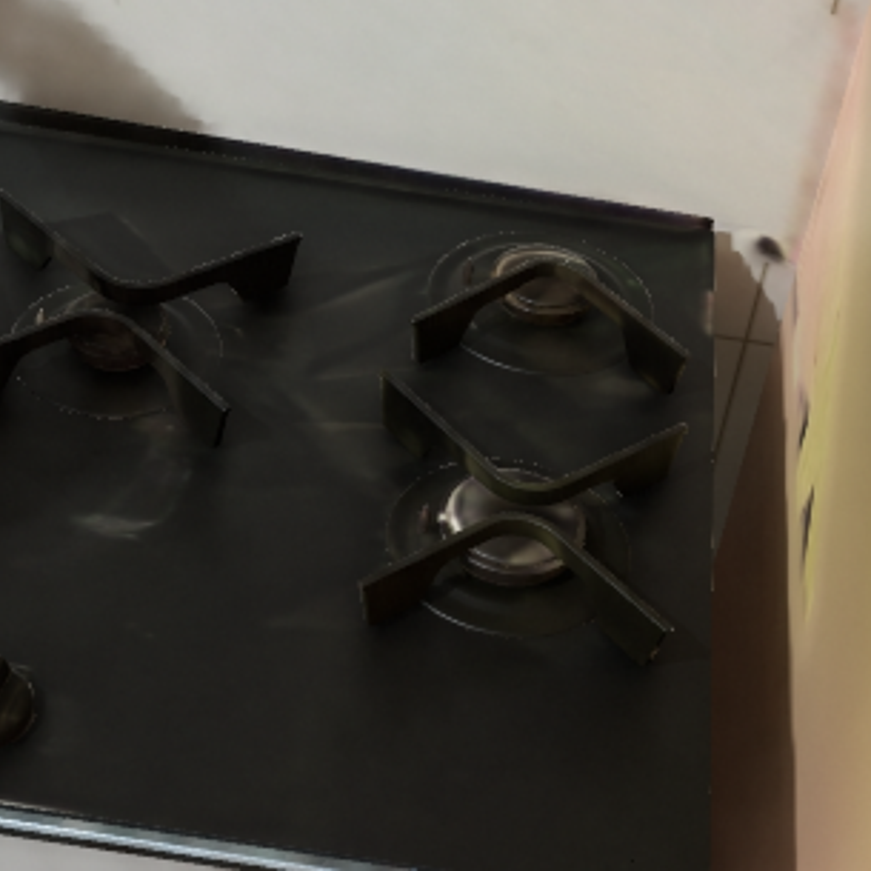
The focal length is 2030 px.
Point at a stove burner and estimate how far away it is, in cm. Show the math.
Position in the image: (132, 361)
Edge pixels: (69, 347), (139, 366)
Span in the image = √((139 - 69)² + (366 - 347)²) = 73 px
Physical span ≈ 4.6 cm
Depth = focal length × physical span / span in the image = 2030 × 4.6 / 73 = 127.9 cm
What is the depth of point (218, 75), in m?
1.47
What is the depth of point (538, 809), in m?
1.08
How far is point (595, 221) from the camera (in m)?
1.48
